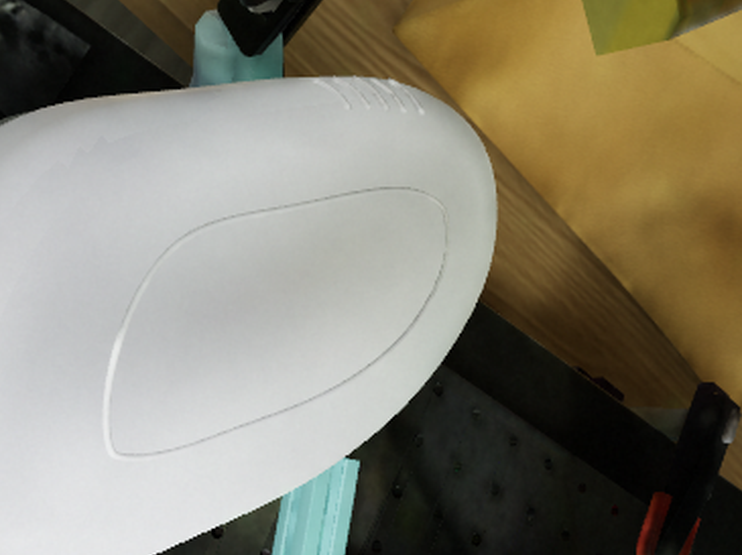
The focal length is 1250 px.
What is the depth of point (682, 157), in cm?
65.7
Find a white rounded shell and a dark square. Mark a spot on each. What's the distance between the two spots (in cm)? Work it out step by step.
White rounded shell: at (82, 436), depth ≈ 26.2 cm
Dark square: at (9, 37), depth ≈ 46.9 cm
Offset across the image ≈ 14.1 cm
Depth offset = 46.9 - 26.2 = 20.7 cm
Straight-line distance = sqrt(offset across the image^2 + depth offset^2) = sqrt(14.1^2 + 20.7^2) = 25.0 cm
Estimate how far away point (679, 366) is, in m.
0.813
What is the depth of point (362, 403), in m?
0.319
